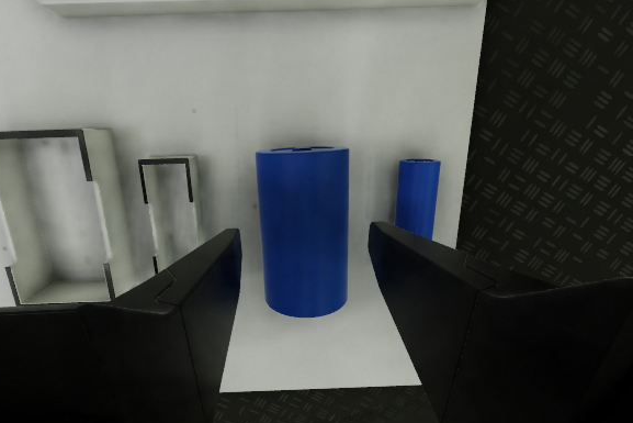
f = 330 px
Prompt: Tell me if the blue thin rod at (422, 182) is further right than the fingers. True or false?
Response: true

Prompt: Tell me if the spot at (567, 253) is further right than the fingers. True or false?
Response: true

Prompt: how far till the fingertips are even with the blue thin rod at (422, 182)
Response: 2.0 cm ahead.

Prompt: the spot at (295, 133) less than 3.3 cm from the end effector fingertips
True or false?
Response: false

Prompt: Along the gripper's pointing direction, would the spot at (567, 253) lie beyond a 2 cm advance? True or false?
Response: true

